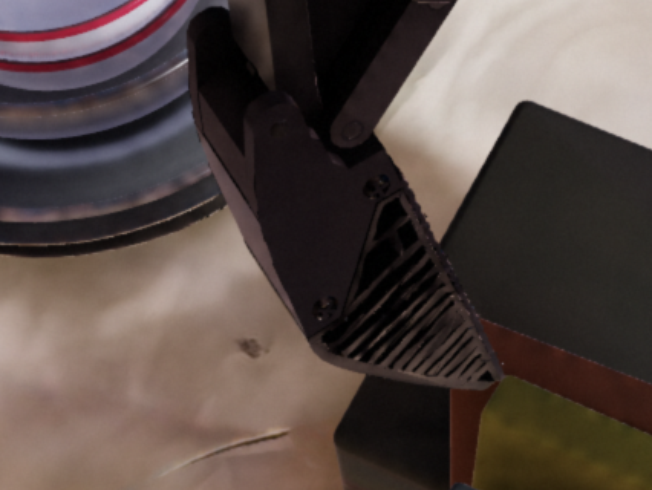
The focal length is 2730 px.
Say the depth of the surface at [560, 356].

From the viewpoint of this photo, the surface at [560, 356] is 55.2 centimetres away.

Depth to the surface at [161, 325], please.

The image puts the surface at [161, 325] at a depth of 69.8 centimetres.

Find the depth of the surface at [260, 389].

Relative to the camera, the surface at [260, 389] sits at a depth of 68.7 centimetres.

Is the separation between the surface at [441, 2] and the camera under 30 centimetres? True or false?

False.

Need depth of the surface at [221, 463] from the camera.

The surface at [221, 463] is at a depth of 67.5 centimetres.

